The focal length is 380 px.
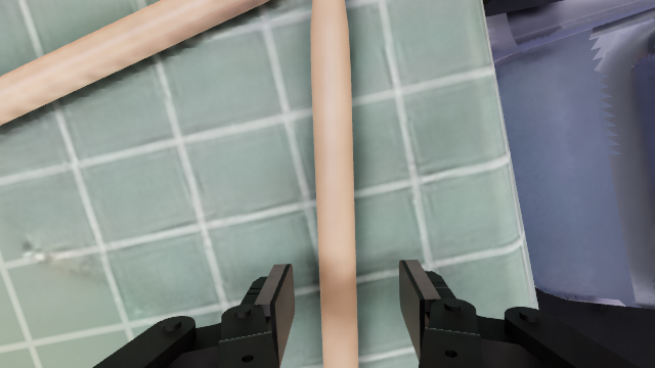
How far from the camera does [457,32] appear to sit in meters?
0.155

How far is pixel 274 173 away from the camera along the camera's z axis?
0.542 ft

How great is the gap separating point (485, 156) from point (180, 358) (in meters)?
0.137

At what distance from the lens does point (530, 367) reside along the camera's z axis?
96 millimetres

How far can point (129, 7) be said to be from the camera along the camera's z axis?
6.12 inches

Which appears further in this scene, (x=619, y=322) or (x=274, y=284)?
(x=619, y=322)

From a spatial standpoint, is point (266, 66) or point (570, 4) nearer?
point (266, 66)

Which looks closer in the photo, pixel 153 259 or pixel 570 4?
pixel 153 259

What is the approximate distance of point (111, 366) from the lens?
8.7cm

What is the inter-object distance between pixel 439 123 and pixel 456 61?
0.085ft

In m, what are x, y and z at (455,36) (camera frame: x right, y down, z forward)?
(0.053, -0.061, 0.155)

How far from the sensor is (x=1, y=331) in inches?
7.07

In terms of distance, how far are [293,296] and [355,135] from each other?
0.072 meters

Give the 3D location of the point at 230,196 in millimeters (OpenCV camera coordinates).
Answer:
(-43, 6, 167)

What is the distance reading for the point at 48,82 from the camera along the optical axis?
0.479ft

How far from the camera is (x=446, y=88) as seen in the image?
0.519ft

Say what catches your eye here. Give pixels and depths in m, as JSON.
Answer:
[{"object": "wooden drumstick", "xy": [334, 202], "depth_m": 0.150}]

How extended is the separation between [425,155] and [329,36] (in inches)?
2.51
